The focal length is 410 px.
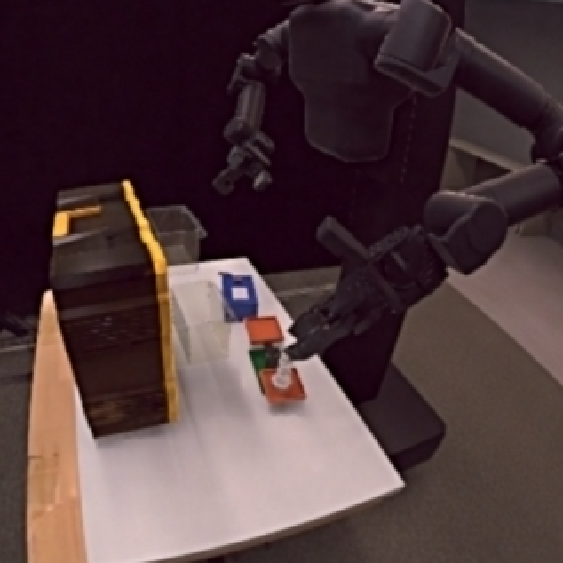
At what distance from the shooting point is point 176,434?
0.634 m

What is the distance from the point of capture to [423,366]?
1.831m

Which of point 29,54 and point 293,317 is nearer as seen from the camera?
point 29,54

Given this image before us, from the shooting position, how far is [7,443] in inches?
45.50

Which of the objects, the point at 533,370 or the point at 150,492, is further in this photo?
the point at 533,370

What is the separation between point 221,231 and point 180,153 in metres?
0.485

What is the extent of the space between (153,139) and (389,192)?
127.4 cm

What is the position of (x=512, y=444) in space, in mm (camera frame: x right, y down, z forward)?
(998, 643, 1442)

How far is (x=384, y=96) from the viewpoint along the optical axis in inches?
27.64

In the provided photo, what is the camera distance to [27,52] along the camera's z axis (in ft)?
4.158

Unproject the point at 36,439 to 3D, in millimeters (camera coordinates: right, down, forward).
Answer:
(-427, 275, 586)

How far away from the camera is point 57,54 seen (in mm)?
1330

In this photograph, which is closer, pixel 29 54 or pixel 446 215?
pixel 446 215

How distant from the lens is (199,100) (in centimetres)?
174.9

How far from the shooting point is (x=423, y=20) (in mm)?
505

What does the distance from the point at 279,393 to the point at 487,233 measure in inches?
17.26

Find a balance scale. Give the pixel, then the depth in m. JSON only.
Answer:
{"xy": [261, 334], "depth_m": 0.826}

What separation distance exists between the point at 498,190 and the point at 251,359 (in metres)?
0.556
